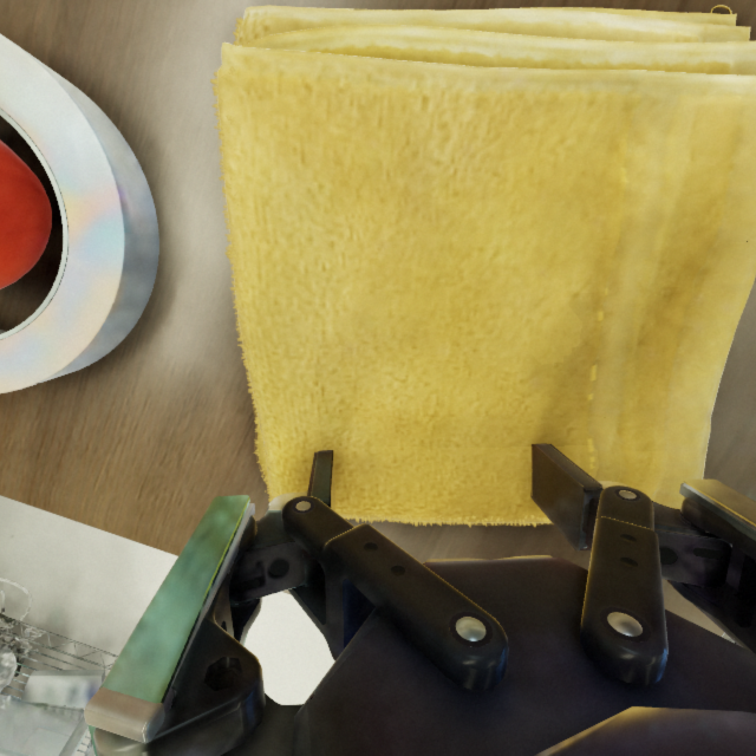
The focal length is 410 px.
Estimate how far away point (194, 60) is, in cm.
13.8
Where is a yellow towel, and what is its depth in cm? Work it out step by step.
Pixel: (386, 326)
Endpoints: (511, 8), (511, 525)
Apparent size = 525 − 8 = 517 px
True size ≈ 17.1 cm
Depth = focal length × true size / apparent size = 410 × 17.1 / 517 = 13.6 cm
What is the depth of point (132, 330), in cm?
16.1
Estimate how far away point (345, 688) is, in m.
0.066
